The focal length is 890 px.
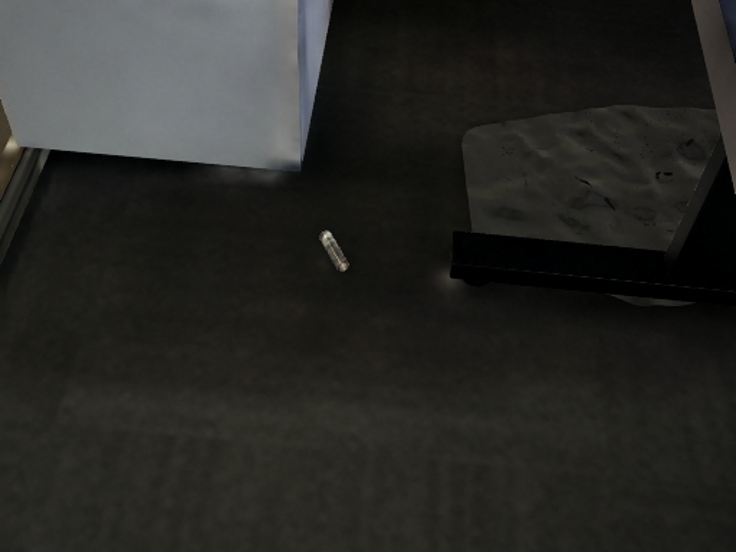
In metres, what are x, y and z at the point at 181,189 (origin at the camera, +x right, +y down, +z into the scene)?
(-0.253, -0.118, 1.214)

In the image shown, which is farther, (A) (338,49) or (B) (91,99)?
(A) (338,49)

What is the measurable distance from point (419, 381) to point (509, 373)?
108 mm

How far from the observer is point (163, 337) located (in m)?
1.058

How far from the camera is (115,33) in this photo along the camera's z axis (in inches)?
41.41

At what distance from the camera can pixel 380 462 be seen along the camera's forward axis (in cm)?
96.6

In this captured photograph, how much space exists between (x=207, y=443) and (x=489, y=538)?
31.6 centimetres

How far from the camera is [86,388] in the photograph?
100.8cm

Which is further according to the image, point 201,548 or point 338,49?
point 338,49

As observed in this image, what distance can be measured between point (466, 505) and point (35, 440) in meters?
0.468

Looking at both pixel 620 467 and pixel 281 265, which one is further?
pixel 281 265

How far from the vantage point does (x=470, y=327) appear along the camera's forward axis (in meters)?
1.087

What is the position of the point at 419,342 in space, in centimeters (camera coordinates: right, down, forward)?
(6.1, 8.0, 106.8)

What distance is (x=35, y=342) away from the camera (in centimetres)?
104.5

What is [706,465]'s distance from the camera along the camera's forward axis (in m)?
0.981

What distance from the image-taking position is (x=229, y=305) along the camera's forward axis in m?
1.092

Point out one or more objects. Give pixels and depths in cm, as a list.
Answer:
- small grey cylinder [339, 259]: 112.5 cm

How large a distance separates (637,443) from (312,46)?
2.150ft
